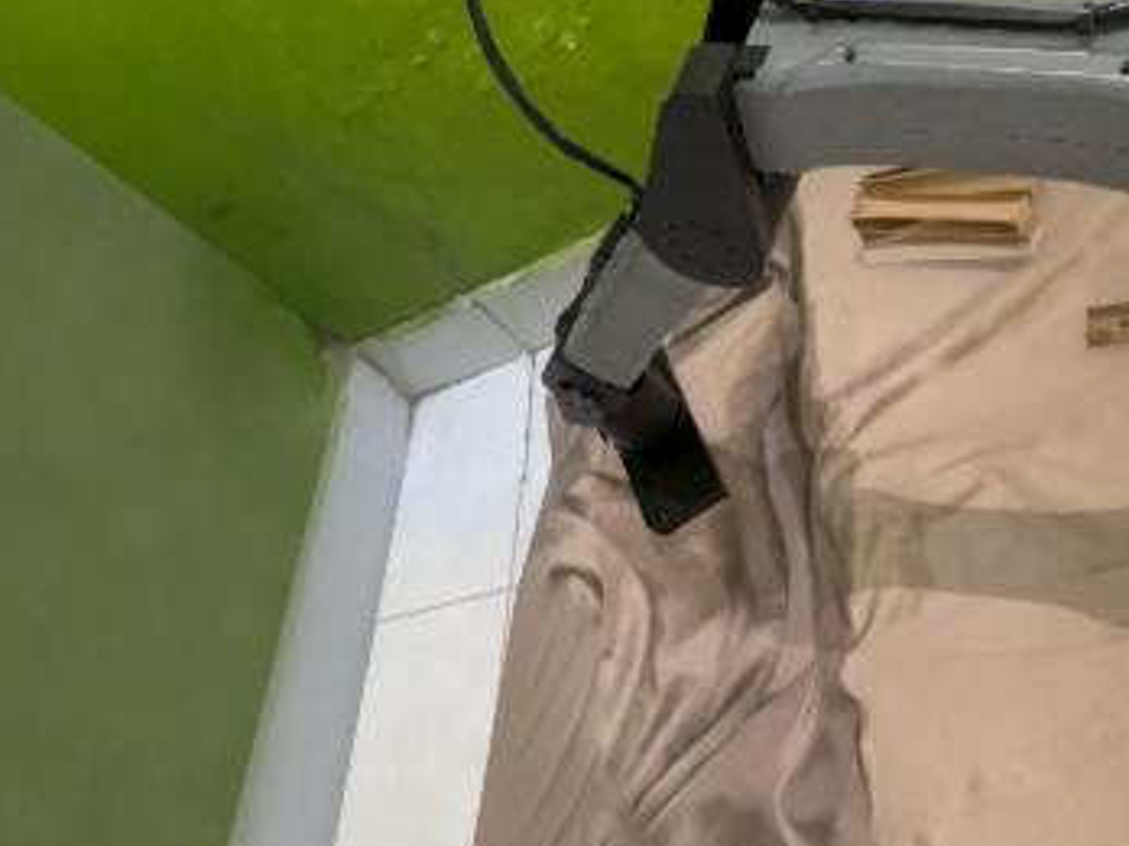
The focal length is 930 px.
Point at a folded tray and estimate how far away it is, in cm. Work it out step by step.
Pixel: (897, 212)
Edge pixels: (847, 213), (1028, 213)
Apparent size = 1028 - 847 = 181 px
Physical size ≈ 13.7 cm
Depth = focal length * physical size / apparent size = 930 * 13.7 / 181 = 70.4 cm
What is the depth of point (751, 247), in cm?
41.6
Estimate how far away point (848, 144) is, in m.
0.362
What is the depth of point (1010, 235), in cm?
66.3
